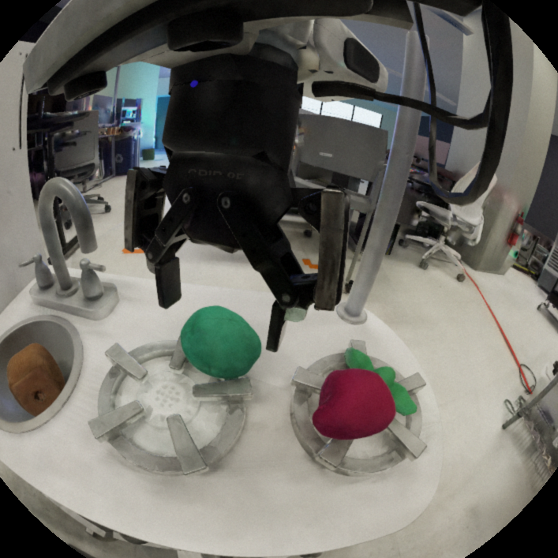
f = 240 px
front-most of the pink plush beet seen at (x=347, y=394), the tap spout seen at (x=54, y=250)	pink plush beet
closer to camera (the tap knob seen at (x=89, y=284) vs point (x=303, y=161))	tap knob seen at (x=89, y=284)
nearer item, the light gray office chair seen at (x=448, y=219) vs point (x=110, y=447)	point (x=110, y=447)
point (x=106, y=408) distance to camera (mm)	138
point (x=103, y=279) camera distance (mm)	285
